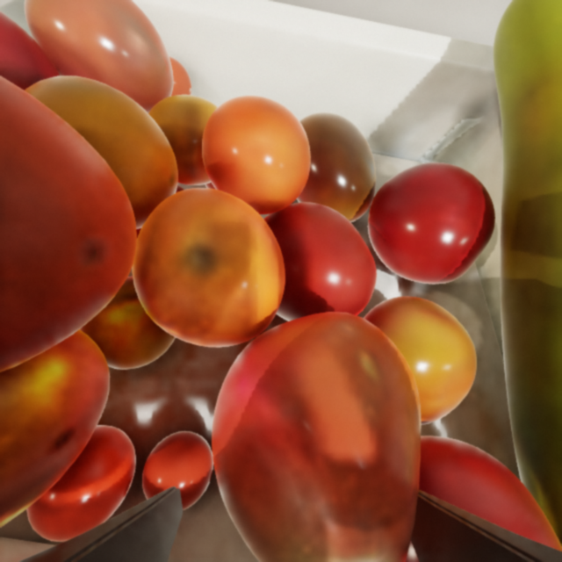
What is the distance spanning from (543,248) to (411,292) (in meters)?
0.082

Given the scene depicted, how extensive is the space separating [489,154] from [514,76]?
0.349 feet

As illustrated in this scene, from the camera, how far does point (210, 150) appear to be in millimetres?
118

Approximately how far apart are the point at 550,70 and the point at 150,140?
21.7 cm

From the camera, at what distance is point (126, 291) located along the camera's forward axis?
0.125 meters

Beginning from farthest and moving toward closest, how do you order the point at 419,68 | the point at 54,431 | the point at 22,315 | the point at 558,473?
the point at 419,68, the point at 558,473, the point at 54,431, the point at 22,315

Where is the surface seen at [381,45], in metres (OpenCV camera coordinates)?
(0.089, -0.209, 0.229)

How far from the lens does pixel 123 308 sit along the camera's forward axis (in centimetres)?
12.0

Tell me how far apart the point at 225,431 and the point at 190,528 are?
8.6 centimetres

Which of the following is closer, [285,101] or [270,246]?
[270,246]

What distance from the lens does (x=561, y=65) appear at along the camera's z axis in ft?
0.464

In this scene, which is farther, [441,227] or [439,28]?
[439,28]

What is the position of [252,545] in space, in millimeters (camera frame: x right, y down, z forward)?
(-8, 76, 74)

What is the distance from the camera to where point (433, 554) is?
0.068m

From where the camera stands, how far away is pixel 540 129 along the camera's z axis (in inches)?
5.51

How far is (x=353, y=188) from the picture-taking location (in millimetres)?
183

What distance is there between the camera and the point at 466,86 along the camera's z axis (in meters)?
0.243
